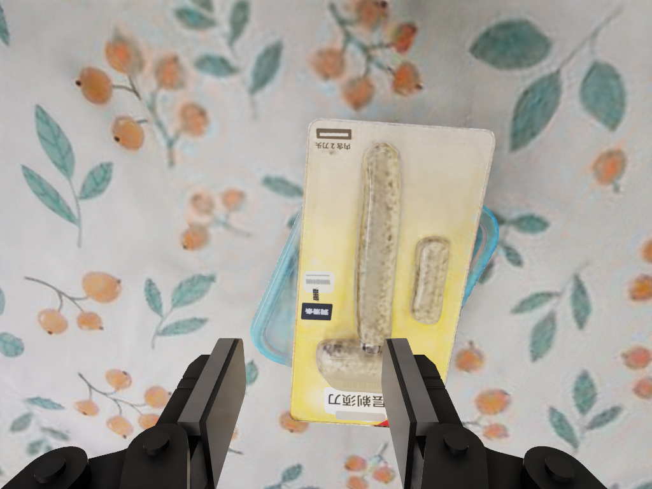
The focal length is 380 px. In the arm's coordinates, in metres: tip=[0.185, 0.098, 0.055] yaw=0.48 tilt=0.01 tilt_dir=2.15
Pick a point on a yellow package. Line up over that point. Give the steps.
Yellow package: pixel (398, 209)
Where the gripper would land: (318, 256)
Gap right in the image ~ 0.042 m
Gap up in the image ~ 0.030 m
Image right, in the arm's axes = (cos(yaw), sin(yaw)) = (cos(0.48), sin(0.48)) = (0.887, 0.462)
Image up, in the arm's axes = (-sin(yaw), cos(yaw)) = (-0.462, 0.887)
Move = gap right * image right + gap up * image up = 0.042 * (0.887, 0.462) + 0.030 * (-0.462, 0.887) = (0.023, 0.046) m
Target = tip + move = (0.185, 0.098) + (0.023, 0.046) = (0.208, 0.144) m
Length of the move = sqrt(0.023**2 + 0.046**2) = 0.051 m
Lined up already (within 0.02 m)? 0.051 >= 0.02, so no
